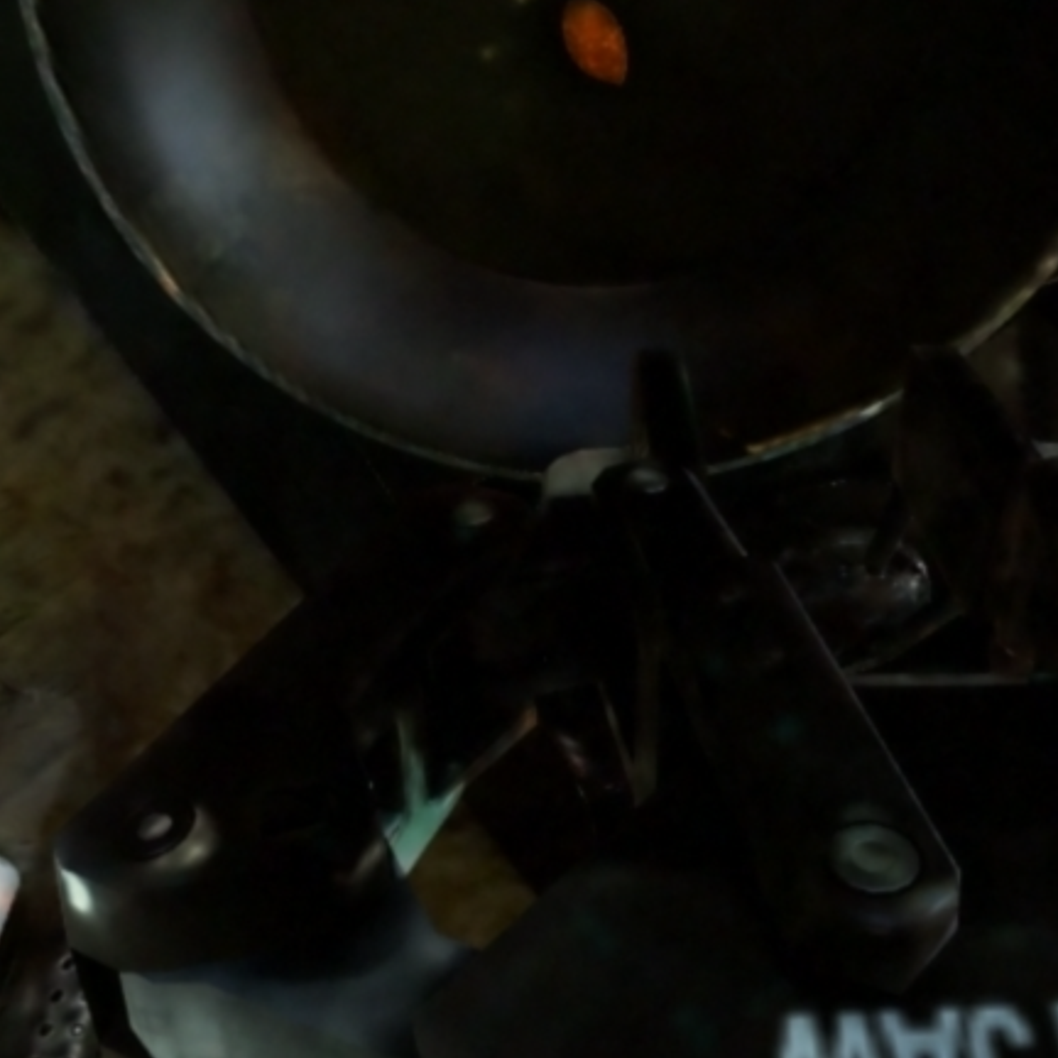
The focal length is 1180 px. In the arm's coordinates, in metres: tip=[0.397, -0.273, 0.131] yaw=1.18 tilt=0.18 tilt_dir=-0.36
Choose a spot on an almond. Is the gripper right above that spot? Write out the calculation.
Almond: pixel (591, 40)
Spot straight below the gripper: (704, 127)
Offset right in the image ≈ -0.025 m
Offset up in the image ≈ 0.022 m
Image right, in the arm's axes = (cos(yaw), sin(yaw)) = (cos(1.18), sin(1.18)) = (0.381, 0.925)
Image up, in the arm's axes = (-sin(yaw), cos(yaw)) = (-0.925, 0.381)
Move = offset right × image right + offset up × image up = -0.025 × (0.381, 0.925) + 0.022 × (-0.925, 0.381) = (-0.030, -0.015) m
New position = tip + move = (0.397, -0.273) + (-0.030, -0.015) = (0.367, -0.288) m
Distance to move = √((-0.030)² + (-0.015)²) = 0.034 m
Lined up (within 0.02 m)? 0.034 ≥ 0.02, so no
